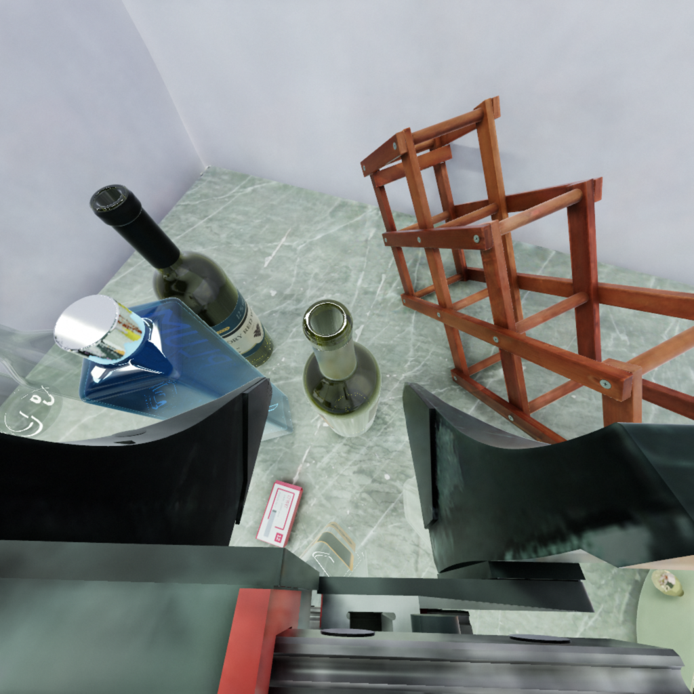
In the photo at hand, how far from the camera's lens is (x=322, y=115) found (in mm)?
493

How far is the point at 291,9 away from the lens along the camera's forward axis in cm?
38.9

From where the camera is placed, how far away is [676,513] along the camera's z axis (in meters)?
0.028

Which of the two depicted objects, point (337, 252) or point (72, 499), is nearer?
point (72, 499)

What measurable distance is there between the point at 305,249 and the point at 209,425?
0.516 m

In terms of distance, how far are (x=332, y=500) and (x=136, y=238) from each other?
36.6cm

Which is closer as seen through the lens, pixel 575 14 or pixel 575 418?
pixel 575 14

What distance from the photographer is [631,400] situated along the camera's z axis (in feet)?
0.642

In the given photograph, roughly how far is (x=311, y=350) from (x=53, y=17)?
608 millimetres

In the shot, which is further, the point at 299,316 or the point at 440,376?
the point at 299,316

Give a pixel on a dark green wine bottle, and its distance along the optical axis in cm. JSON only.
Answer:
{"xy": [347, 381], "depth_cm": 22.2}

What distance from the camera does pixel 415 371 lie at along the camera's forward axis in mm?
444

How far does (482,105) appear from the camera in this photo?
321 millimetres

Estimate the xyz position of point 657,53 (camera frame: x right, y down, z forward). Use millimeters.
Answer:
(328, -310, 295)

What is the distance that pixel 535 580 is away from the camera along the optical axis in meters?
0.063

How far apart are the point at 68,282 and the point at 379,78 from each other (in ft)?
2.106

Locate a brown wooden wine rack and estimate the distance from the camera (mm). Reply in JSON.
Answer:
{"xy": [621, 386], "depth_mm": 189}

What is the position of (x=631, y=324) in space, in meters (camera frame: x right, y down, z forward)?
(0.463, -0.037, 0.455)

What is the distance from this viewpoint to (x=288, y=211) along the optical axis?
23.63 inches
